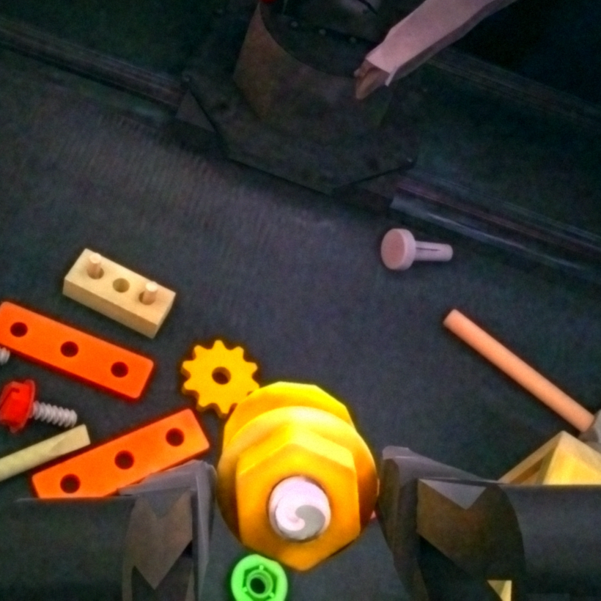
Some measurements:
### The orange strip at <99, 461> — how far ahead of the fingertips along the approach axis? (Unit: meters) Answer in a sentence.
Depth-wise, along the approach, the orange strip at <99, 461> lies in front of the fingers by 0.343 m.

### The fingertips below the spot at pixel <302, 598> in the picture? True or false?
False.

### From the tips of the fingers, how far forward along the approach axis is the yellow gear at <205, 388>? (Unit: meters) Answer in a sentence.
Looking down the gripper's axis, the fingertips are behind the yellow gear at <205, 388> by 0.389 m.

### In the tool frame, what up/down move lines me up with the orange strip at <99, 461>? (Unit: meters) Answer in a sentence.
The gripper's vertical error to the orange strip at <99, 461>, expressed in its own frame, is 0.114 m down.

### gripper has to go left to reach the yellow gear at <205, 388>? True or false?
True.

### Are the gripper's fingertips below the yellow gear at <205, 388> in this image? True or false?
True.

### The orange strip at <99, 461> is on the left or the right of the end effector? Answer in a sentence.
With respect to the fingers, the orange strip at <99, 461> is located on the left.

